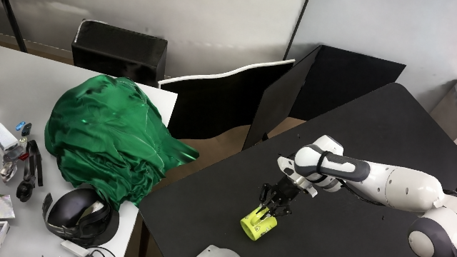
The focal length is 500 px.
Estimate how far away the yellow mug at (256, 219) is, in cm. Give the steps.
Physical span: about 8.1 cm
Edges: (251, 212), (265, 232)
Apparent span = sqrt((265 - 251)^2 + (232 - 212)^2) = 24 px
Distance = focal length * physical span / apparent span = 500 * 8.1 / 24 = 168.8 cm
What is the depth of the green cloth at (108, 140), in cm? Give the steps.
Physical span: about 44.0 cm
Edges: (65, 92), (152, 188)
Apparent span = sqrt((152 - 65)^2 + (188 - 92)^2) = 130 px
Distance = focal length * physical span / apparent span = 500 * 44.0 / 130 = 169.2 cm
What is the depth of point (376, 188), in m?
1.299
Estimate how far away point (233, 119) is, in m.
2.811
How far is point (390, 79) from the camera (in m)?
2.602
